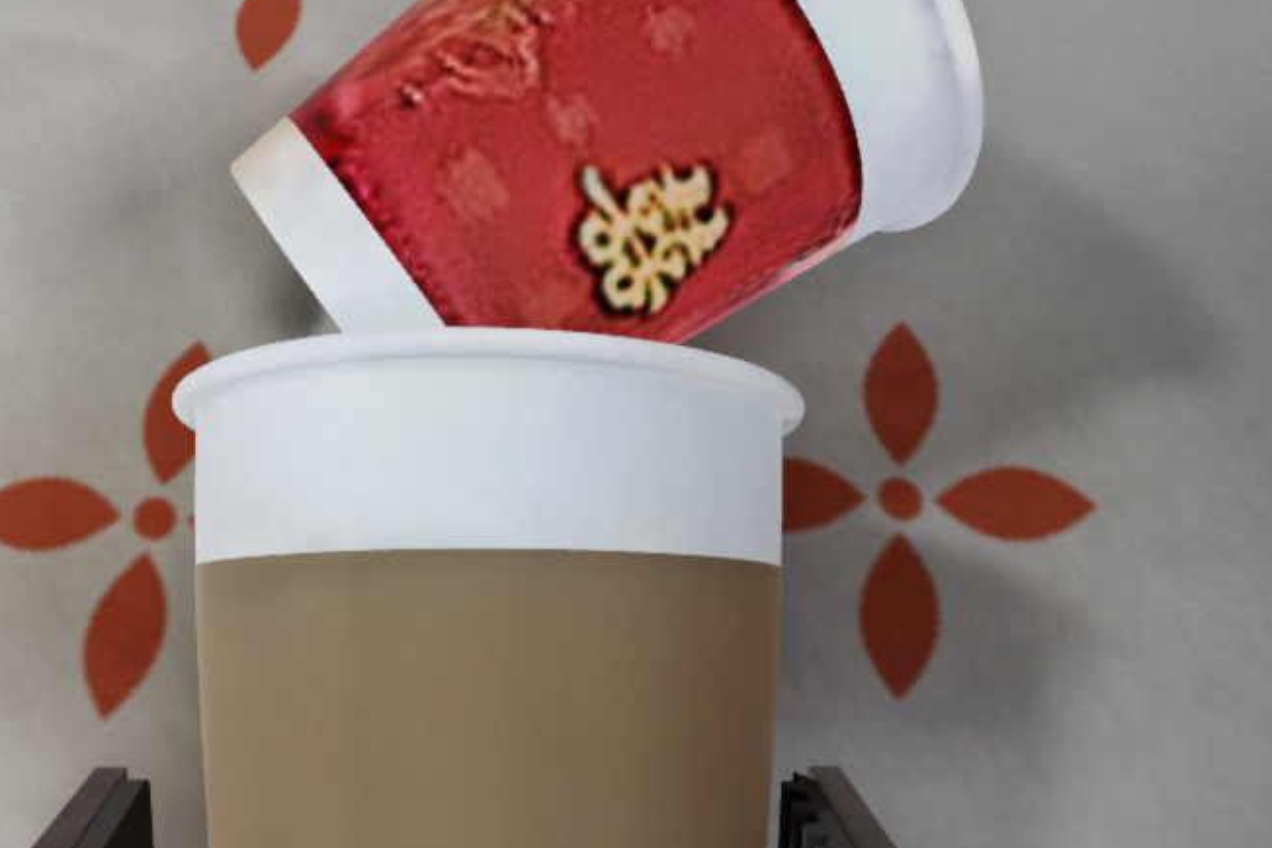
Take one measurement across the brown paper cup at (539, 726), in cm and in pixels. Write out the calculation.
True size ≈ 5.8 cm
Opposite edges: (201, 726), (775, 726)
Apparent size = 775 - 201 = 574 px
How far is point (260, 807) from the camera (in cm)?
9.3
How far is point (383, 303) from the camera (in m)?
0.11
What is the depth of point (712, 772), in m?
0.10
